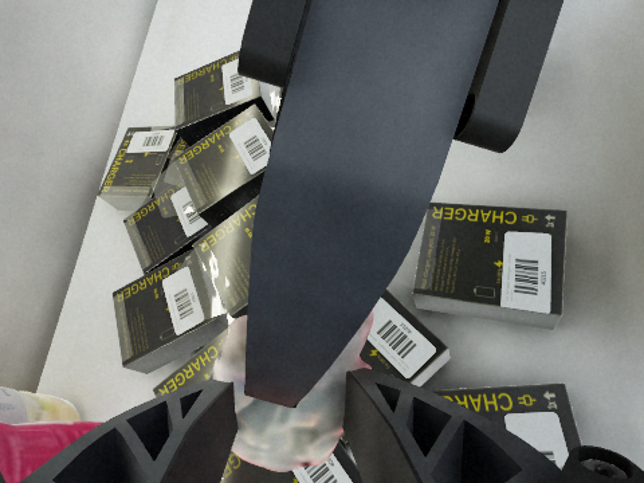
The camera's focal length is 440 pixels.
Determine whether the surface at column 215, row 207 is located at a distance greater than 90 centimetres from the camera.
Answer: no
How far is the surface at column 319, row 274 from me, looking through this camera in centimeters? No need to be exact.
Answer: 7 centimetres
How far is the black box at pixel column 522, row 277 from me, looking through this camera in centimeters? No need to be exact.
Answer: 29 centimetres
Depth estimate for the surface at column 164, row 281, please. In centimeters, please. No need to be exact.
Answer: 38 centimetres
Tell me the distance from the camera to the surface at column 489, row 450. In centimeters, please. No need to be exact.
Answer: 8 centimetres
how far the black box at pixel column 522, row 277 from the surface at column 311, row 295
In centimeters, please. No need to be exact.
Answer: 26 centimetres
depth of the surface at column 311, row 295
In centimeters, please. No need to be exact.
Answer: 7 centimetres
